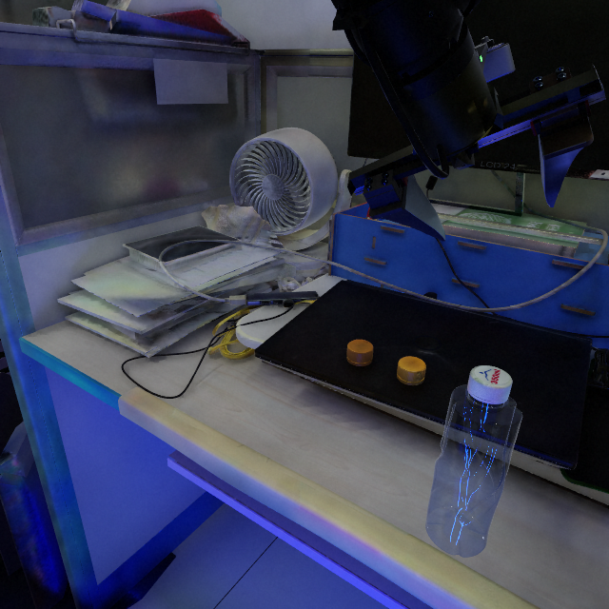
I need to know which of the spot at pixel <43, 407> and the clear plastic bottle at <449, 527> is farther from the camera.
the spot at pixel <43, 407>
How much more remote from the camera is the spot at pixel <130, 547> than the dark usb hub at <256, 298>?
37.6 centimeters
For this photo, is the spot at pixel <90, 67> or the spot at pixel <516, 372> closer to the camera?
the spot at pixel <516, 372>
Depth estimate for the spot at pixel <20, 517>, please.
97.5 centimeters
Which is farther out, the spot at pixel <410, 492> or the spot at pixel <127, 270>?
the spot at pixel <127, 270>
